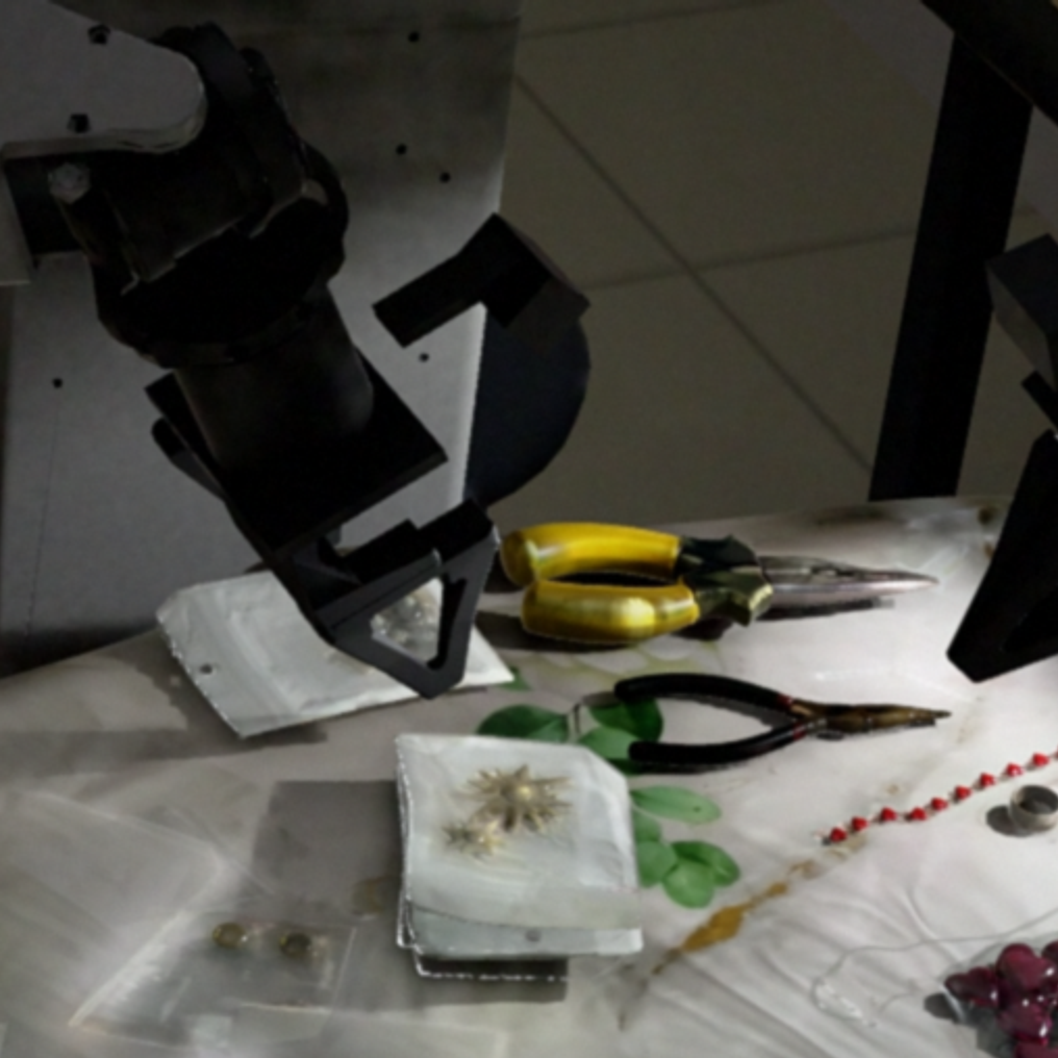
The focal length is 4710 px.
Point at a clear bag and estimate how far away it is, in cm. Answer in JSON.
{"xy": [186, 984], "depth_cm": 148.1}
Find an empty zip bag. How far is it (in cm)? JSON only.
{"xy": [103, 869], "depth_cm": 152.3}
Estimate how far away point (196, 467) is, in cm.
160.9
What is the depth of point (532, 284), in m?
1.546
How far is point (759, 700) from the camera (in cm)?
162.8
